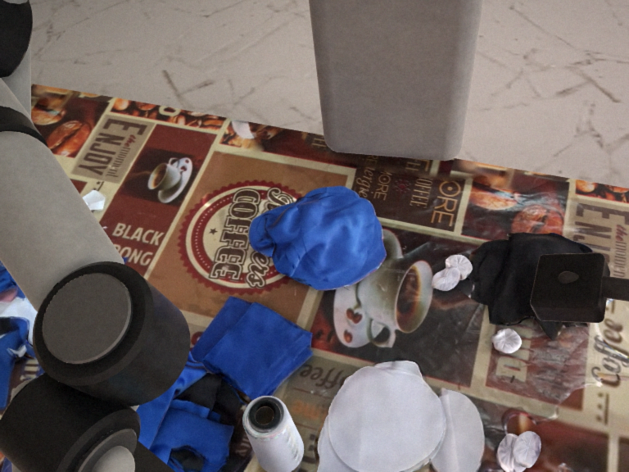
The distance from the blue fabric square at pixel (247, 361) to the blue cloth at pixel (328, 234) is 17.8 cm.
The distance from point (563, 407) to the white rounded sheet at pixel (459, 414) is 10.1 cm.
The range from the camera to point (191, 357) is 67.0 cm.
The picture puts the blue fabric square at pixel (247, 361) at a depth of 66.6 cm.
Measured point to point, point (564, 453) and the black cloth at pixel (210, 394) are 34.7 cm apart.
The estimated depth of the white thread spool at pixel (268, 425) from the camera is 52.4 cm.
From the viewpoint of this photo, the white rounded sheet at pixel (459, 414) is 62.4 cm away.
